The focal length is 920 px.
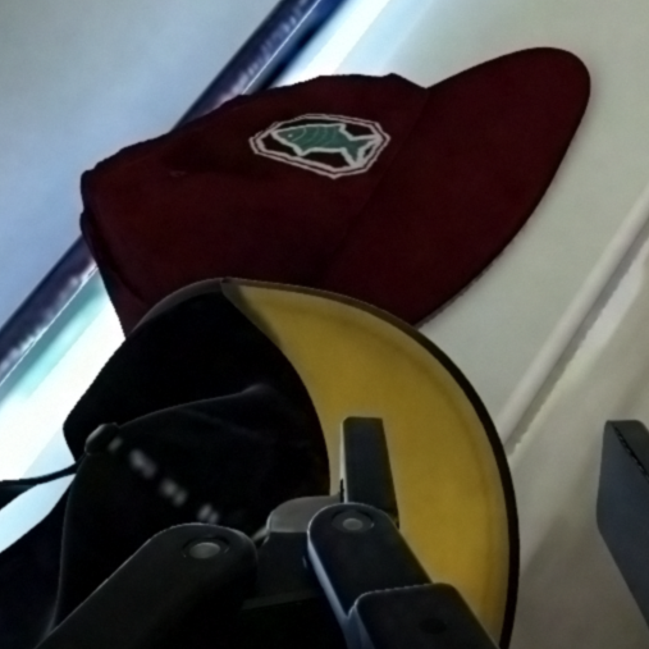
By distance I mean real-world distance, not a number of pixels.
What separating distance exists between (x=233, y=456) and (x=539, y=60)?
0.21m

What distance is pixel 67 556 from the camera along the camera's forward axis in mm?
326

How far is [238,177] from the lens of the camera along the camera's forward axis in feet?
1.24

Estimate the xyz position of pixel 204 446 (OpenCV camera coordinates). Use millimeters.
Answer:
(-42, 42, 325)

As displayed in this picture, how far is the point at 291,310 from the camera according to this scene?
0.27 m

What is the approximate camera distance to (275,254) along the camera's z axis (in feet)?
1.21

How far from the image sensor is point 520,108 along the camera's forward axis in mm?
360

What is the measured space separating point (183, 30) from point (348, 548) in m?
0.58

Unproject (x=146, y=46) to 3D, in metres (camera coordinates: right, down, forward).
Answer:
(-0.119, -0.187, 0.627)

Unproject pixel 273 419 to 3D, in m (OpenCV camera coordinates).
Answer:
(-0.018, 0.034, 0.329)

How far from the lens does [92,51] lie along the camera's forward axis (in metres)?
0.61

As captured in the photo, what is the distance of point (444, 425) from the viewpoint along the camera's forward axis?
219 mm

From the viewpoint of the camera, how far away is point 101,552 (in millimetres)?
317

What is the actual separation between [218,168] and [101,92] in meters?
0.25

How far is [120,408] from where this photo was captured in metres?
0.41
